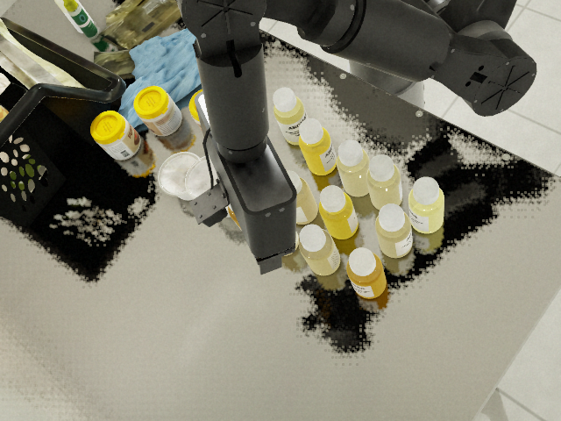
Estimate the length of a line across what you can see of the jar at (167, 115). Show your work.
Actual size ~ 5.6 cm
Edge pixels: (148, 128), (178, 108)
Apparent size = sqrt((178 - 148)**2 + (128 - 108)**2) = 36 px
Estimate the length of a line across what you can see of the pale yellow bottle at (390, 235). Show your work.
Actual size ~ 4.1 cm
Edge pixels: (377, 238), (411, 232)
Apparent size = sqrt((411 - 377)**2 + (238 - 232)**2) = 35 px
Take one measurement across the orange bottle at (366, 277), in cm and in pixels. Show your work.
Actual size ~ 3.9 cm
Edge pixels: (351, 282), (383, 272)
Apparent size = sqrt((383 - 351)**2 + (282 - 272)**2) = 34 px
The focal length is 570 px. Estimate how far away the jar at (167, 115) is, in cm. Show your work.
Distance = focal length * actual size / apparent size = 570 * 5.6 / 36 = 88.7 cm
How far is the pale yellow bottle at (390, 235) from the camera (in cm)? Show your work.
Distance = focal length * actual size / apparent size = 570 * 4.1 / 35 = 66.8 cm
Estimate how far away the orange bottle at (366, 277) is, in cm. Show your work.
Distance = focal length * actual size / apparent size = 570 * 3.9 / 34 = 65.4 cm
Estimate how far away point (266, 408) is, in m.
0.700
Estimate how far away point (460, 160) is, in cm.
76.8
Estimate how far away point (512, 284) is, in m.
0.689
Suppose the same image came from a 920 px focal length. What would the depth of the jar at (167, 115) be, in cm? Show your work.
Distance = focal length * actual size / apparent size = 920 * 5.6 / 36 = 143.1 cm
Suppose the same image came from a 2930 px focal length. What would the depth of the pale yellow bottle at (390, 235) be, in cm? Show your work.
Distance = focal length * actual size / apparent size = 2930 * 4.1 / 35 = 343.2 cm
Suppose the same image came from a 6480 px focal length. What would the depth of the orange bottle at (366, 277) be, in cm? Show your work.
Distance = focal length * actual size / apparent size = 6480 * 3.9 / 34 = 743.3 cm
